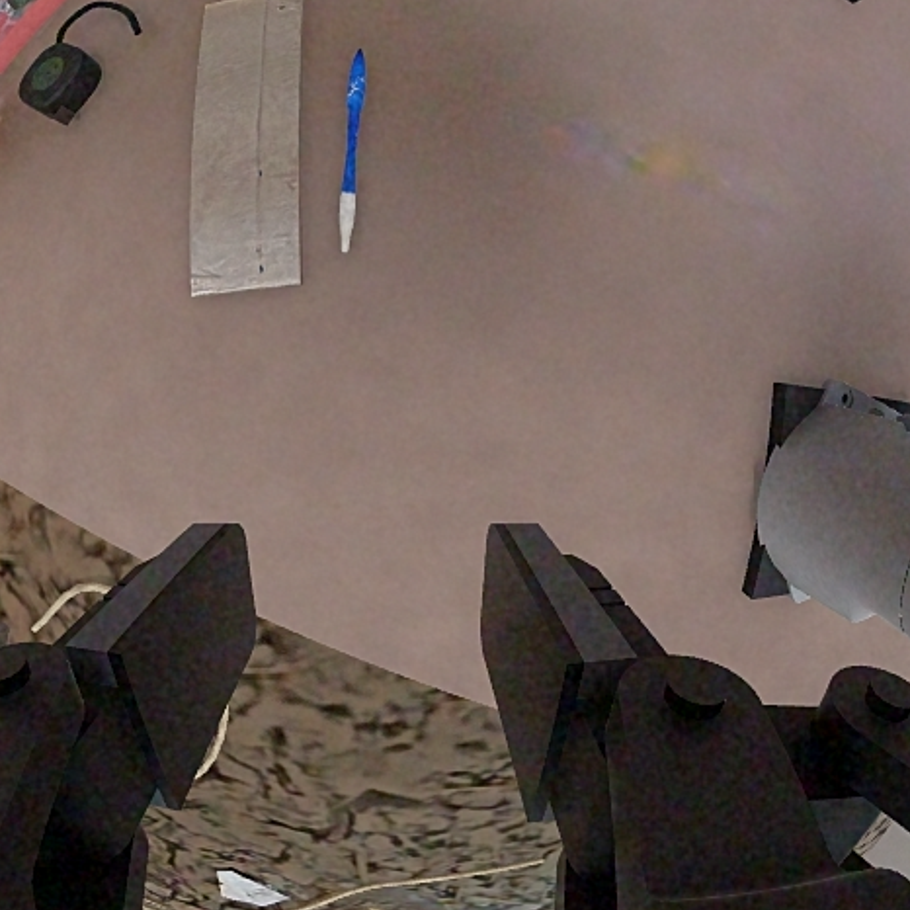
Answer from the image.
The left/right displacement of the beige rectangular slab at (260, 110) relative to the tool tip is 3 inches to the left.
Along the gripper's pointing direction, the black tape measure at (51, 77) lies ahead of the fingertips by 9 inches.
Right now, point (204, 217) is 12 inches from the gripper tips.
In the wrist view, the vertical jog that puts the tool tip in line with the beige rectangular slab at (260, 110) is 8 inches up.
In the gripper's own frame, the black tape measure at (51, 77)'s up/down displacement from the approach line is 10 inches up.
The fingertips will meet point (364, 77) after a gripper-frame move of 1 inch to the left, 9 inches up and 9 inches forward.
